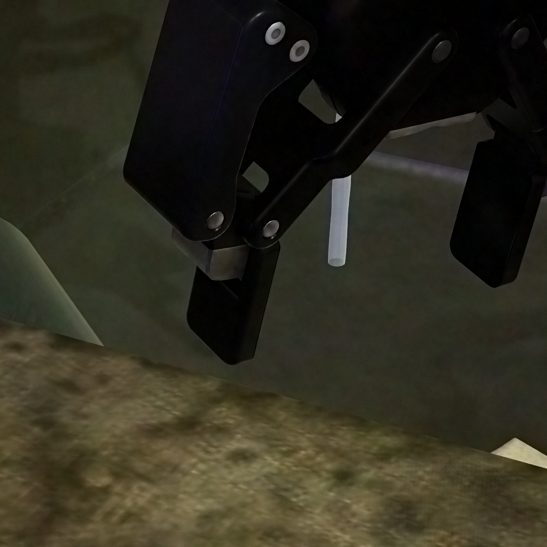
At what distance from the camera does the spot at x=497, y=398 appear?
60.3 cm.

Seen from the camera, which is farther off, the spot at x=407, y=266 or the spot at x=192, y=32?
The spot at x=407, y=266.

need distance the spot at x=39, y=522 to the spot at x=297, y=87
17.9 cm.

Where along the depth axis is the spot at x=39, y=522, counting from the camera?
28.5 cm.

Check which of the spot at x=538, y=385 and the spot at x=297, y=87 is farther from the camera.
The spot at x=538, y=385.

